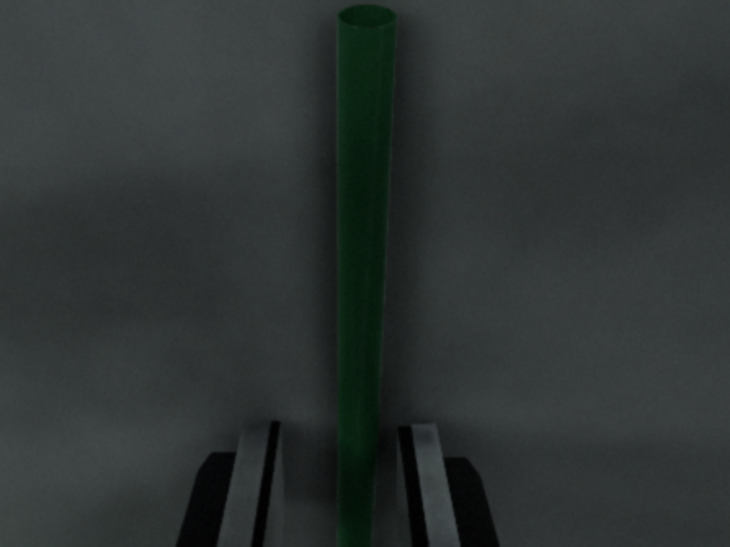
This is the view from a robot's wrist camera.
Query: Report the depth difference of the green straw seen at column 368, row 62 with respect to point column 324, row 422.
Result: -53 millimeters, approximately.
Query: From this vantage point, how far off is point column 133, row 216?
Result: Approximately 123 millimeters.
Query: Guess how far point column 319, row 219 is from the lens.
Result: 123 millimeters or so.
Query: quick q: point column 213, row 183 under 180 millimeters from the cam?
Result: Yes
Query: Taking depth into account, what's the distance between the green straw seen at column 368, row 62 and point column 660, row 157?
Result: Around 45 millimeters.
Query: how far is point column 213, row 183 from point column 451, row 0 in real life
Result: Roughly 42 millimeters.
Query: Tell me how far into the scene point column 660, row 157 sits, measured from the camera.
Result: Approximately 116 millimeters.
